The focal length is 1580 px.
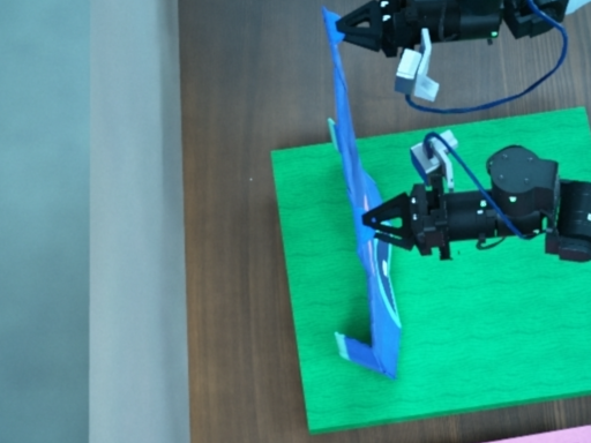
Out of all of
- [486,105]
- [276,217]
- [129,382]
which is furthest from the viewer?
[276,217]

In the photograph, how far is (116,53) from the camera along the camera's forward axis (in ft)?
5.890

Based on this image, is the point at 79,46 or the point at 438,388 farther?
the point at 79,46

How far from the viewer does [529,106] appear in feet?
8.060

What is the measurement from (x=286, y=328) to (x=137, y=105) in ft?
1.643

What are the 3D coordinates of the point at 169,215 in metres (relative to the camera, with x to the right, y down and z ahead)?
(-0.177, -0.009, 2.207)

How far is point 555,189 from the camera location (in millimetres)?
1723

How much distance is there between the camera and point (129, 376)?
1.700 metres

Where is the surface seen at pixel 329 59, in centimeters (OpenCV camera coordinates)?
(5.4, -25.9, 252.0)

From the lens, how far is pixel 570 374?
2.174 m

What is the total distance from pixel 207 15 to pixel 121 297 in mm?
979

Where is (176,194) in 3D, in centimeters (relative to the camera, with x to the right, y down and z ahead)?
(-17.5, -4.0, 232.1)

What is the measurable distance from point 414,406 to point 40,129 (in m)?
1.457

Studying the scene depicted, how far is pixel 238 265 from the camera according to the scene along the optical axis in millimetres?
2365

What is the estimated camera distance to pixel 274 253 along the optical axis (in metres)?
2.370

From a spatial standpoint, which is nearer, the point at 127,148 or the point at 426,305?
the point at 127,148

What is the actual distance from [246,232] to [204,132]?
0.624 feet

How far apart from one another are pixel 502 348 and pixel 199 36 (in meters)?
0.743

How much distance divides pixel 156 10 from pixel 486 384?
704 millimetres

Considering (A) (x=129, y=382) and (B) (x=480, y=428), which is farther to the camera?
(B) (x=480, y=428)

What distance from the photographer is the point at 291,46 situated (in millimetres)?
2535

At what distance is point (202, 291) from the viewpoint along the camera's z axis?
2.350 metres

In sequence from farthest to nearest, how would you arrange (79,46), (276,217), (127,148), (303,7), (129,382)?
(79,46)
(303,7)
(276,217)
(127,148)
(129,382)
